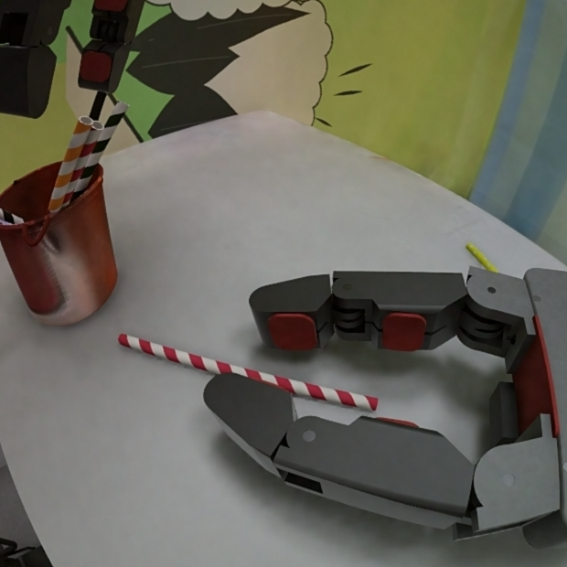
At what distance from the camera does the orange striped straw at 58,196 appear? Spell it out.
one hundred eighty-seven millimetres

How far is the red container at 47,247 to the orange striped straw at 58,196? Spell it out.
forty-three millimetres

Compare point 253,448 with point 314,307: which one is closer to the camera?
point 253,448

Check which of the red container at 47,247 and point 556,469 is farther from the camera.
the red container at 47,247

Find the distance between point 298,295 and the camera. Spell it out.
two hundred twenty-one millimetres

what depth is point 120,117 at
Spell it out.
two hundred four millimetres

So which is further, point 100,201 or point 353,489?
point 100,201

I'm wondering how far point 298,295 is from point 100,201. Spell it out.
one hundred sixty-eight millimetres

